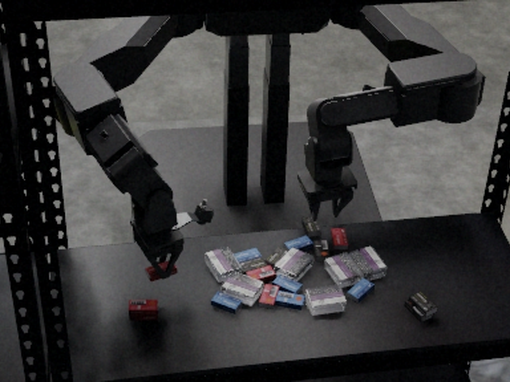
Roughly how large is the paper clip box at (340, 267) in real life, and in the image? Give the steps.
Physical size: about 7.2 cm
Edge pixels: (332, 256), (354, 284)
Apparent size = sqrt((354 - 332)^2 + (284 - 256)^2) = 36 px
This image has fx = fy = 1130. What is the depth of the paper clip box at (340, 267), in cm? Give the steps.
Distance = focal length * physical size / apparent size = 1130 * 7.2 / 36 = 226.0 cm
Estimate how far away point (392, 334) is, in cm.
204.9
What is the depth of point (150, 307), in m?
2.034
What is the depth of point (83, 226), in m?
3.084
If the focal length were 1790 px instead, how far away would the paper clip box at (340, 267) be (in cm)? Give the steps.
Distance = focal length * physical size / apparent size = 1790 * 7.2 / 36 = 358.0 cm
